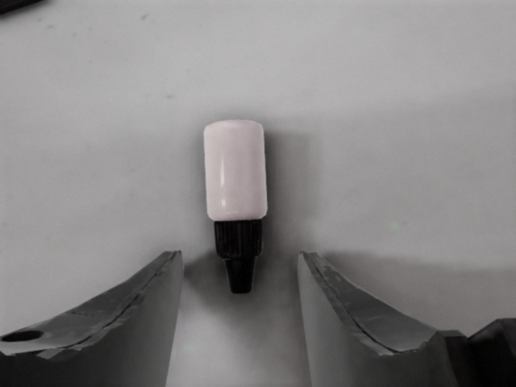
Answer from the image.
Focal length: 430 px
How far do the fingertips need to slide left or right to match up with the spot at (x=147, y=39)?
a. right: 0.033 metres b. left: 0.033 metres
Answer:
b
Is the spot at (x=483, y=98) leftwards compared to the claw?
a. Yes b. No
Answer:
b
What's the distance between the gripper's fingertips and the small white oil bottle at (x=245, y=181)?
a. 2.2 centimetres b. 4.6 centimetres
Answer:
a
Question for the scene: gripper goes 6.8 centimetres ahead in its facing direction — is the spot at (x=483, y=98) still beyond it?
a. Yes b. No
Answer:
b
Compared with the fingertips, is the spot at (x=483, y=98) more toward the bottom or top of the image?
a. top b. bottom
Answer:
a
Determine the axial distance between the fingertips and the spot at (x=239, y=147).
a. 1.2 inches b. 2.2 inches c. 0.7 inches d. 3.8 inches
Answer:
c
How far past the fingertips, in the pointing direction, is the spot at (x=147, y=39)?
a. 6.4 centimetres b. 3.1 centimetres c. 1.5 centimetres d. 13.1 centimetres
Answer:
a
